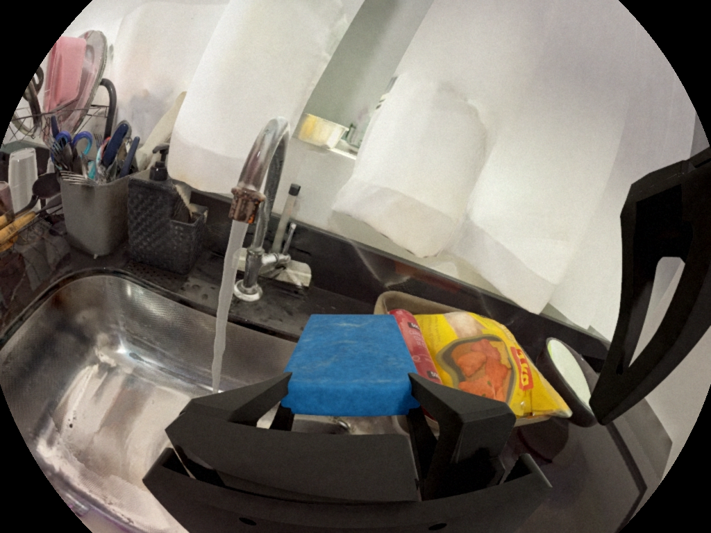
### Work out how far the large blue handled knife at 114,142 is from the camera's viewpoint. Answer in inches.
9.4 inches

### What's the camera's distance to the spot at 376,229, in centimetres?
28.5 centimetres

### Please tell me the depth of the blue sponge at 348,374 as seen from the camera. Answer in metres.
0.126 metres

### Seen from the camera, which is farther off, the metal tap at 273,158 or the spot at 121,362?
The spot at 121,362

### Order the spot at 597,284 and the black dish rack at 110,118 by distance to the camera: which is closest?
The black dish rack at 110,118

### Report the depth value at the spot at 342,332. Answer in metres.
0.180 metres

